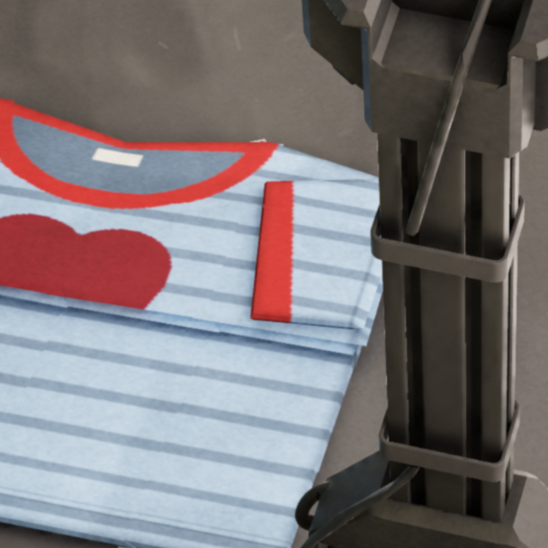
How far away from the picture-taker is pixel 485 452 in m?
1.085

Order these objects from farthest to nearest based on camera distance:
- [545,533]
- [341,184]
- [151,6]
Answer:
[151,6]
[341,184]
[545,533]

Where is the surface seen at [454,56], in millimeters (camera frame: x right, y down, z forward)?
(53, -64, 935)

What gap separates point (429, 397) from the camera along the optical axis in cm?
106.7

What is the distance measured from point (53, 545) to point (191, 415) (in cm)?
9.9

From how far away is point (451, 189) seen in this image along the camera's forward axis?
97.3 centimetres

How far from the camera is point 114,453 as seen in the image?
1440 millimetres

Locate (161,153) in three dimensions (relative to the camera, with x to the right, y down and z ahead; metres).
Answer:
(-0.056, -0.061, 1.606)

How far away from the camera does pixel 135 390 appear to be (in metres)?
1.472

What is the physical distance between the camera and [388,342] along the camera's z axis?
3.439 feet

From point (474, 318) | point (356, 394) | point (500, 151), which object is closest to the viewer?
point (500, 151)

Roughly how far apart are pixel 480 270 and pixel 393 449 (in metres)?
0.117

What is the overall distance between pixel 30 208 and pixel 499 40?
25.52 inches

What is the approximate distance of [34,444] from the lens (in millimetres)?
1444

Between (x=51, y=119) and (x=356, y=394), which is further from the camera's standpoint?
(x=51, y=119)

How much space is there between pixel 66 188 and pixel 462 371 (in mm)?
551

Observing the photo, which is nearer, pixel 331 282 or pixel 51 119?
pixel 331 282

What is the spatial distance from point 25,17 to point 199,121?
0.421 ft

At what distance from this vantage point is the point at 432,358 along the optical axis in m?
1.049

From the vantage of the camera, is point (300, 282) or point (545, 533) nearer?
point (545, 533)

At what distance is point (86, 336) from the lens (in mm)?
1500

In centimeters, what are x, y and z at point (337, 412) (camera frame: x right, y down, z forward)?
(2.9, 6.4, 146.6)

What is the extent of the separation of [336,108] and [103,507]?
320 mm
